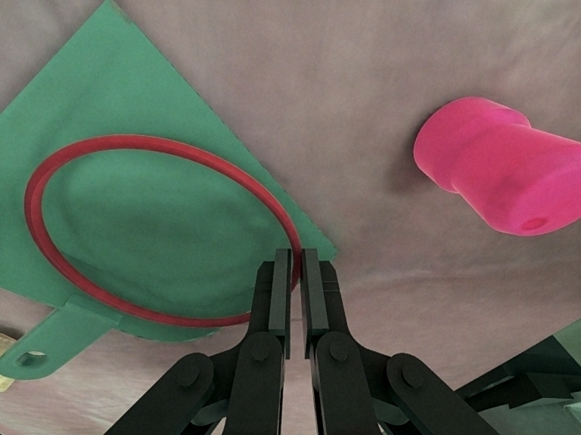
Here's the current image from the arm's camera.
depth of the small pink cylinder near (484, 153) -> 70mm
Is point (134, 407) located more distant from the camera compared to the red ring near (32, 218)? -> No
Kindly provide the distance between the red ring near (32, 218) and the small pink cylinder near (484, 153). -> 160mm
Need depth of point (160, 99) from the camera. -> 85mm
How far does the camera sit from point (561, 351)? -> 344mm
If I'm looking through this camera, how far away is point (552, 377)? -> 290mm
